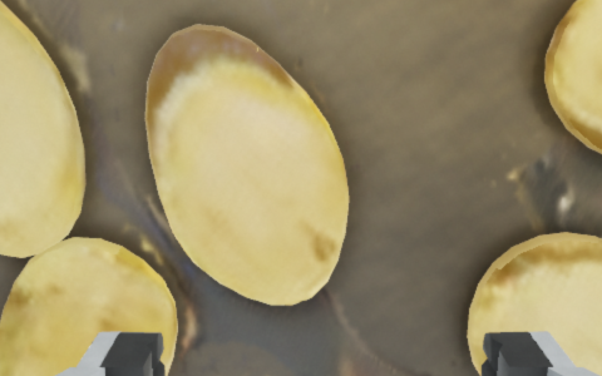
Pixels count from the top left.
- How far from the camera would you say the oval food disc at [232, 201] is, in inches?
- It's roughly 8.3 inches from the lens.
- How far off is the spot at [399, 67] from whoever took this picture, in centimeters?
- The depth is 20.8 centimeters.
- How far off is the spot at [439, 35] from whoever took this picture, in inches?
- Approximately 8.1 inches.
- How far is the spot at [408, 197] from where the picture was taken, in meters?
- It's 0.222 meters away.
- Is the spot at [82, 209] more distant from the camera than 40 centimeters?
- no
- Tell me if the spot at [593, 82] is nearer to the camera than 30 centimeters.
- yes
